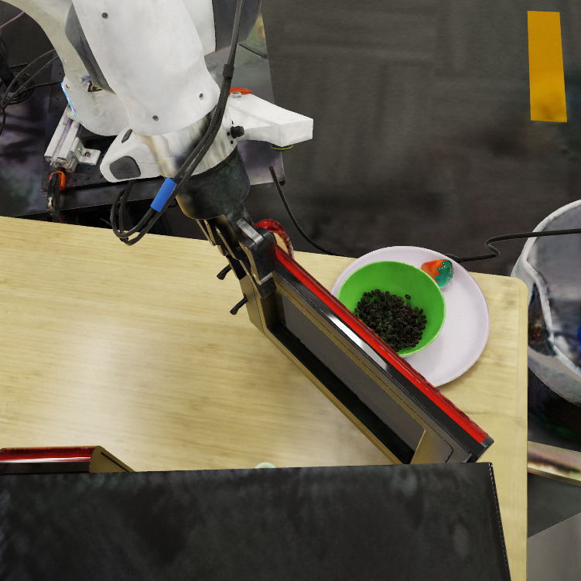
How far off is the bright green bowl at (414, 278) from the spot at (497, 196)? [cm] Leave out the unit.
128
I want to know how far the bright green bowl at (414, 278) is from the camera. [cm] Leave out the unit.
95
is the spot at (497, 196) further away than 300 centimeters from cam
Nope
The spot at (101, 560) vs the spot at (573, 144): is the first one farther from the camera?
Nope
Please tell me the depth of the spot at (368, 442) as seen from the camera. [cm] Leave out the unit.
88
